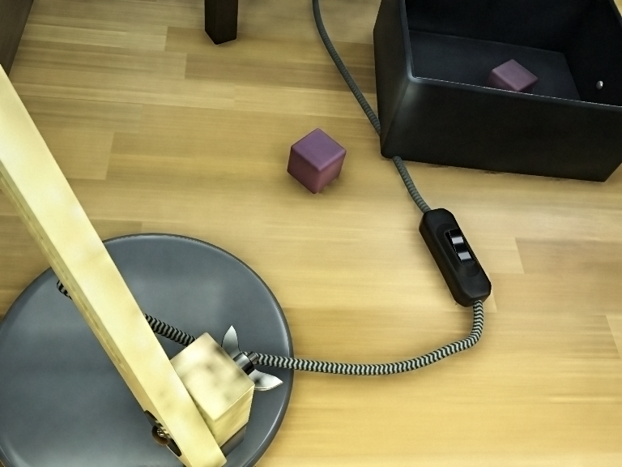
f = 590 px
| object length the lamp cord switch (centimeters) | 6.3 |
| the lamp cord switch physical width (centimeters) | 2.2 |
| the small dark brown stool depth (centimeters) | 42.1 |
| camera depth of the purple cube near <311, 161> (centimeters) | 35.5 |
